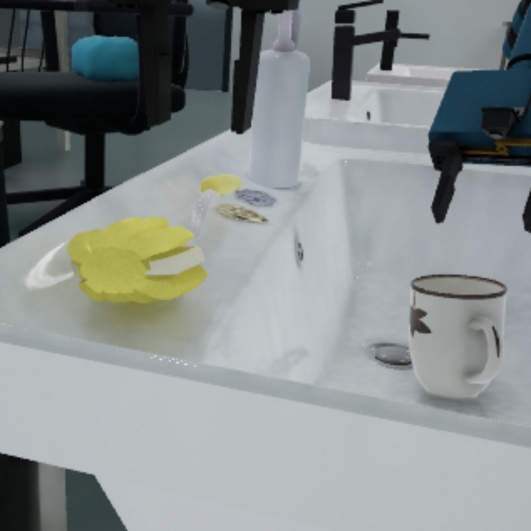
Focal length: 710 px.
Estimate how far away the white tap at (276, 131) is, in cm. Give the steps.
Physical span ≈ 12.0 cm
Edge pixels: (272, 187), (284, 51)
Span in pixels = √((284 - 272)² + (187 - 51)²) = 137 px
Distance = focal length · physical span / span in pixels = 710 · 12.0 / 137 = 62.2 cm
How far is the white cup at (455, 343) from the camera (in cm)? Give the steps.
Physical span ≈ 11.3 cm
Edge pixels: (452, 401), (459, 274)
Span in pixels = √((459 - 452)² + (401 - 274)²) = 127 px
Distance = focal length · physical span / span in pixels = 710 · 11.3 / 127 = 63.2 cm
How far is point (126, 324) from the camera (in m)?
0.356
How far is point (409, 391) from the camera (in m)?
0.626
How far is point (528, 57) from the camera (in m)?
0.703
